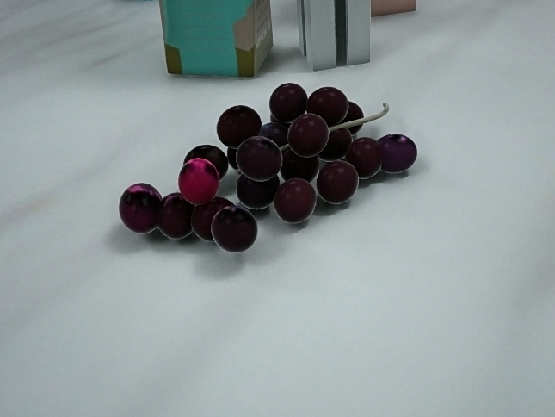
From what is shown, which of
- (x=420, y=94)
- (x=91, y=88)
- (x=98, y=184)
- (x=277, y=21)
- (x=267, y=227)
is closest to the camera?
(x=267, y=227)

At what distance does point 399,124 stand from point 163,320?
178mm

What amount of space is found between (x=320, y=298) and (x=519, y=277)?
78 mm

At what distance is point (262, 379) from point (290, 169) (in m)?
0.112

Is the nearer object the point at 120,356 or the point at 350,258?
the point at 120,356

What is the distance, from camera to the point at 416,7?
52.6 centimetres

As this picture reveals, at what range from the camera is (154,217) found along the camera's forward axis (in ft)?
0.985

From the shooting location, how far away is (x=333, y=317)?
0.869 feet

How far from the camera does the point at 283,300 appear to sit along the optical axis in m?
0.275

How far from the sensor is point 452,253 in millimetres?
290

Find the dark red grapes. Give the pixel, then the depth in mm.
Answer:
(212, 214), 294 mm

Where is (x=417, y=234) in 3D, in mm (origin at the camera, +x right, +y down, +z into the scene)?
(59, 11, 302)

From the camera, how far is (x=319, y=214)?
1.046 feet

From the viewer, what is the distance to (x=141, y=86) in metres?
0.442

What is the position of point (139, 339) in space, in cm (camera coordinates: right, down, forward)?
(-5.0, 4.8, 26.2)

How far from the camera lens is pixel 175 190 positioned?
34.3cm

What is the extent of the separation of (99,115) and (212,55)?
0.078m

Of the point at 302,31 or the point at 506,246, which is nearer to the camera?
the point at 506,246
